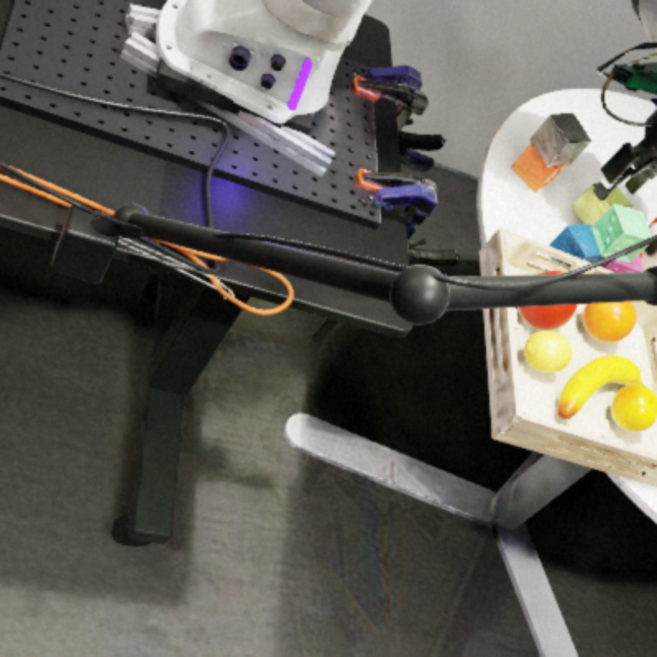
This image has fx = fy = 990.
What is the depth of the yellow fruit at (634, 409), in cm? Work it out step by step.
Actual size ≈ 6.0 cm
Opposite edges: (634, 384), (634, 431)
Size in pixels = 431 - 384 = 47 px
Distance from the camera = focal length * actual size / size in pixels = 990 * 6.0 / 47 = 126.4 cm
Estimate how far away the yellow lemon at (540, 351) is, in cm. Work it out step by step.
Actual size ≈ 5.9 cm
Opposite edges: (523, 351), (571, 351)
Size in pixels = 571 - 523 = 48 px
Distance from the camera = focal length * actual size / size in pixels = 990 * 5.9 / 48 = 121.7 cm
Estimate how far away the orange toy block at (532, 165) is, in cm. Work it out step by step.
Actual size ≈ 6.1 cm
Opposite edges: (520, 155), (551, 180)
Size in pixels = sqrt((551 - 520)^2 + (180 - 155)^2) = 40 px
Distance from the camera = focal length * actual size / size in pixels = 990 * 6.1 / 40 = 151.0 cm
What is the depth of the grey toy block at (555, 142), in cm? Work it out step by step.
Actual size ≈ 7.5 cm
Opposite edges: (539, 154), (581, 124)
Size in pixels = sqrt((581 - 539)^2 + (154 - 124)^2) = 52 px
Distance from the camera = focal length * actual size / size in pixels = 990 * 7.5 / 52 = 142.8 cm
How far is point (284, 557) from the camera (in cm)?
177.9
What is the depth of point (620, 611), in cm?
211.5
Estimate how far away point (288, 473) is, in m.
1.88
